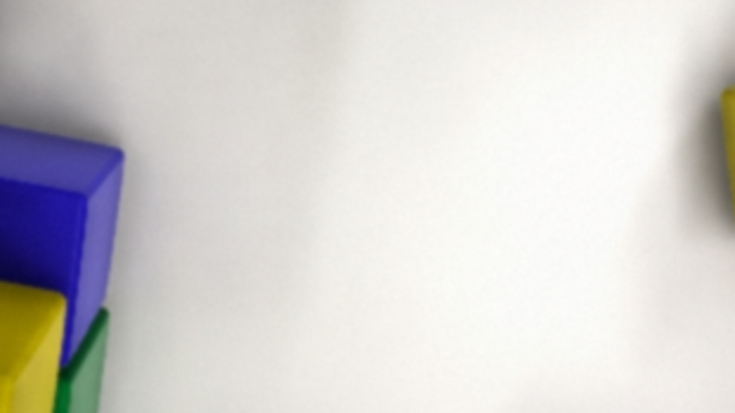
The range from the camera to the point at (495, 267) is 293mm.
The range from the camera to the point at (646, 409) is 311mm.
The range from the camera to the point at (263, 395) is 303mm.
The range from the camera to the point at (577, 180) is 286mm.
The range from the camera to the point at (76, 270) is 235mm.
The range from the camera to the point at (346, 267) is 291mm.
